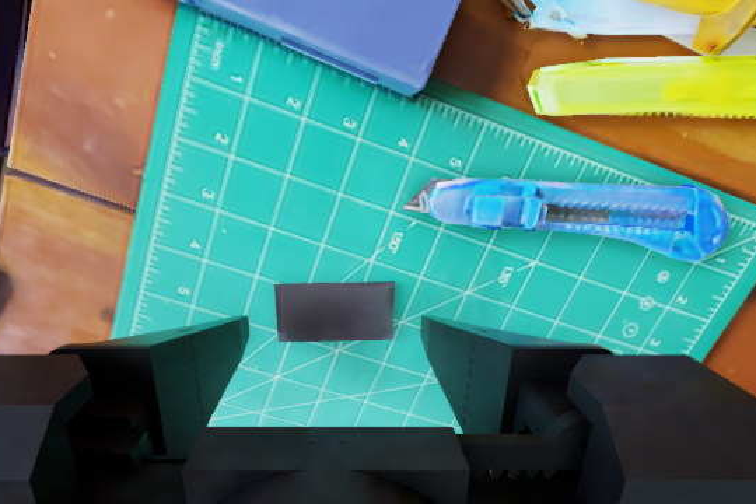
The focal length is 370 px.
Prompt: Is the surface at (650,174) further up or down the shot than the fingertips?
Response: The surface at (650,174) is further up in the shot.

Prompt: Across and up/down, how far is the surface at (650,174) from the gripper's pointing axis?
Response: Move the gripper 14.5 centimetres to the right and 6.5 centimetres up.

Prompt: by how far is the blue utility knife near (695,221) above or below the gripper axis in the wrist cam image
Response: Approximately 4.5 centimetres up.

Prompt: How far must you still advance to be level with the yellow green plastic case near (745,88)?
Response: About 1.3 centimetres.

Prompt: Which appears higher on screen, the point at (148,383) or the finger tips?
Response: In the picture, the finger tips appear higher than the point at (148,383).

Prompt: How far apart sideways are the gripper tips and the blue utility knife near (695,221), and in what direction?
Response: Something like 16.3 centimetres to the right.

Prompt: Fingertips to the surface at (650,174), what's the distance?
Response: Close to 16.1 centimetres.

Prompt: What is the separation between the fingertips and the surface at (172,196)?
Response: About 9.4 centimetres.

